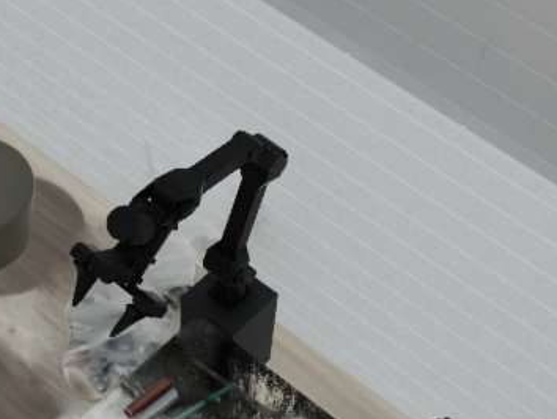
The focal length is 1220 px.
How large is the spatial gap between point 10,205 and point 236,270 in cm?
60.8

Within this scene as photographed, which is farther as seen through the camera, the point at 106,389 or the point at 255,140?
the point at 106,389

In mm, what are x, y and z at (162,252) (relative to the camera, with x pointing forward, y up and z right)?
(2710, -96, -256)

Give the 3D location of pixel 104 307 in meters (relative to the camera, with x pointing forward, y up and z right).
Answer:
(2.588, -0.209, -0.369)

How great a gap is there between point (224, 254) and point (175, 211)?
0.345 m

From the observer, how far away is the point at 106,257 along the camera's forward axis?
6.523ft

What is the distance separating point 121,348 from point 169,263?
0.245 metres

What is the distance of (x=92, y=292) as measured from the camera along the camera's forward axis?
2.630m

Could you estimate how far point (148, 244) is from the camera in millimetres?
2019

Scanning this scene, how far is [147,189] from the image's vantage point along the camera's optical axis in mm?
2025

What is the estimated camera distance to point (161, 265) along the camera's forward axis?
8.796 feet

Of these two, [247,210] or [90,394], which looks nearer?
[247,210]

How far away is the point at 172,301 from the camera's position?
263.0cm

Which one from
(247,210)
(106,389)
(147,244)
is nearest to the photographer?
(147,244)

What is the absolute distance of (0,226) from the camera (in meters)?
2.630

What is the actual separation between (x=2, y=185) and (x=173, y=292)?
0.443 m

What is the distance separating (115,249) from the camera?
202.3 centimetres
